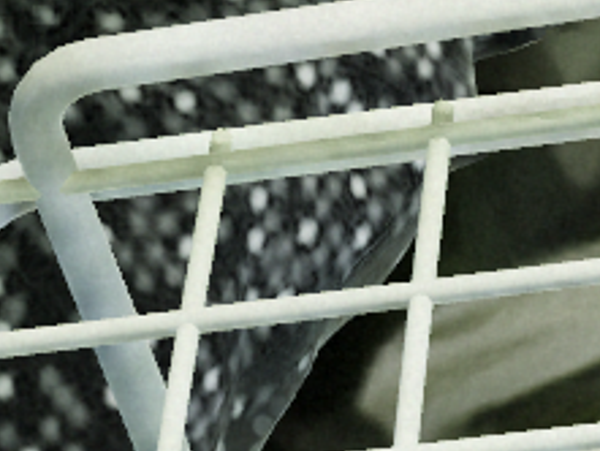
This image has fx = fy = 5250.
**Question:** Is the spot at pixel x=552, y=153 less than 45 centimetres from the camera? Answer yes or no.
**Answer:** no

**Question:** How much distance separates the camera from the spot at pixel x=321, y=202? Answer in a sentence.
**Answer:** It's about 100.4 centimetres away.

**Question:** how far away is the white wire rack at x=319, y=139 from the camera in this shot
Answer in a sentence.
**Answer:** I'd say 59.9 centimetres.

